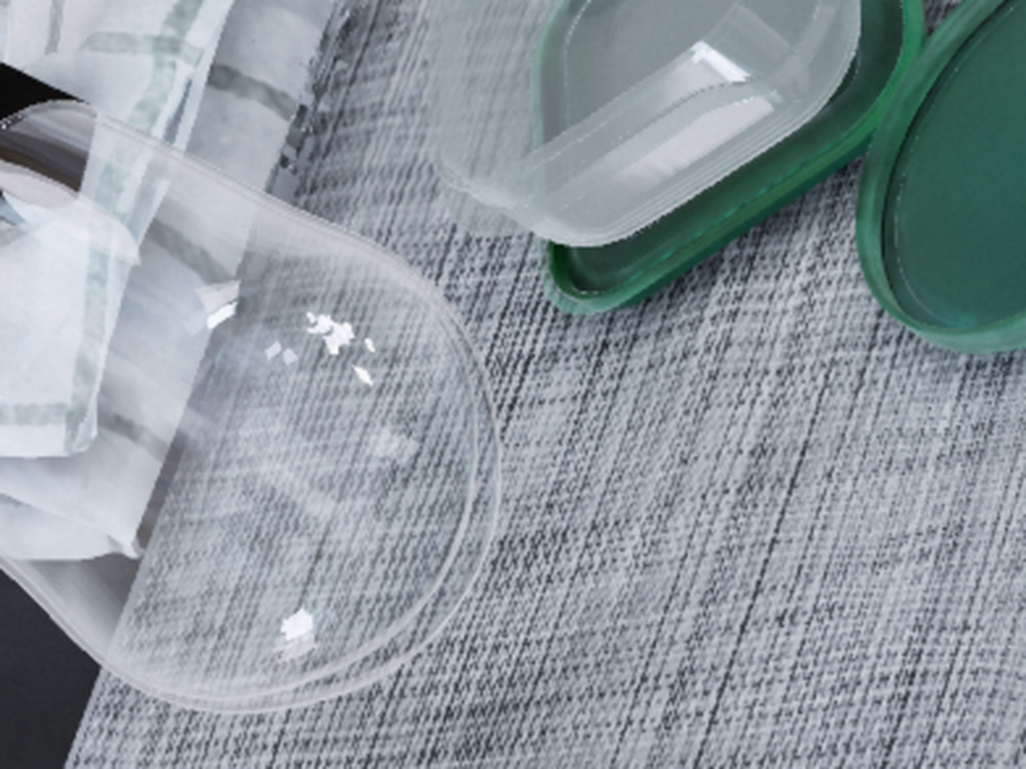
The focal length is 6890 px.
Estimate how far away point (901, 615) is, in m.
1.147
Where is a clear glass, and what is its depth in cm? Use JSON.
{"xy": [153, 329], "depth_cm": 117.4}
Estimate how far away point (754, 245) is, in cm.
123.1
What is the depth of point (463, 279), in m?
1.293
